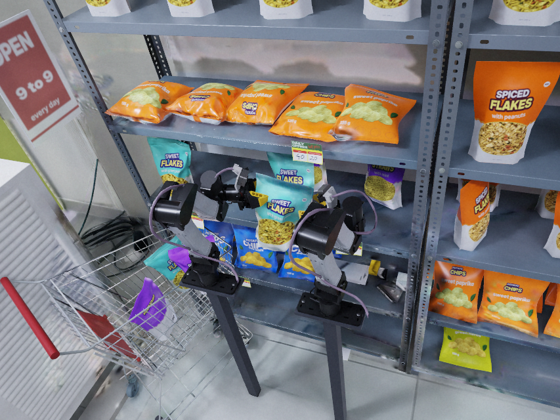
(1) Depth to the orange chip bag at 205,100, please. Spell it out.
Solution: one hundred forty-four centimetres
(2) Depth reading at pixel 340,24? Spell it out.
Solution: one hundred four centimetres
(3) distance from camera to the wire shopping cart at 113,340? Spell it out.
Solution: one hundred sixty-four centimetres
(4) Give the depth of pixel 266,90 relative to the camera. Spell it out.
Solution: one hundred forty-three centimetres
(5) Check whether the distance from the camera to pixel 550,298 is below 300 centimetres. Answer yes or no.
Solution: yes
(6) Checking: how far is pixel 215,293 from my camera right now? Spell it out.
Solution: one hundred forty-three centimetres
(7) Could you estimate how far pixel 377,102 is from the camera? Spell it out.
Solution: one hundred twenty-nine centimetres
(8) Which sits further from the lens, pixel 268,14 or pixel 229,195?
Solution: pixel 229,195
